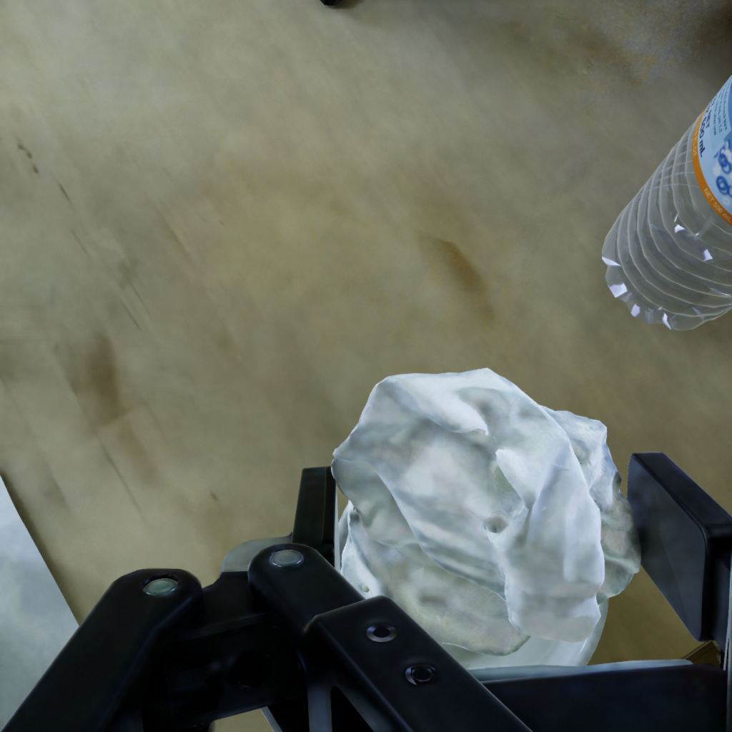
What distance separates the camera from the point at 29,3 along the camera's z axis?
39.1cm

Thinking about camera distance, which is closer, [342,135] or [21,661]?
[21,661]

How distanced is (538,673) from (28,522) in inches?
11.12

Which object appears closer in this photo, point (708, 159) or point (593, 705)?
point (593, 705)

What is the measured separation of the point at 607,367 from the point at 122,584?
27.9 cm

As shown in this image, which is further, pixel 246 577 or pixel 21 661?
pixel 21 661

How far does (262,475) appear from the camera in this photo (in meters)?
0.34

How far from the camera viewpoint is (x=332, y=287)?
360 mm

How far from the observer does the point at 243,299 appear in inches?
14.06

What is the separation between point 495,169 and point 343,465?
0.845ft

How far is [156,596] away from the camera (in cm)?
11.3

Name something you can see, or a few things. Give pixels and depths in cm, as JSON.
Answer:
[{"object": "white crumpled paper towel", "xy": [492, 502], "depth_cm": 13.1}]

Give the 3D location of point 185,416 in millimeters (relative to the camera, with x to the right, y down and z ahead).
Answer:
(-78, 22, 343)

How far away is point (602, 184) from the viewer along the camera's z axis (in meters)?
0.38

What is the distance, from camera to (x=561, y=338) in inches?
14.06

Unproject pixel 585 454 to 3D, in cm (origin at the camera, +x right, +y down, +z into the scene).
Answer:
(4.2, 1.7, 15.3)

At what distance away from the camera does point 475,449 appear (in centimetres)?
13.5

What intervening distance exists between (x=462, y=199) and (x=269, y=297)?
0.333 ft
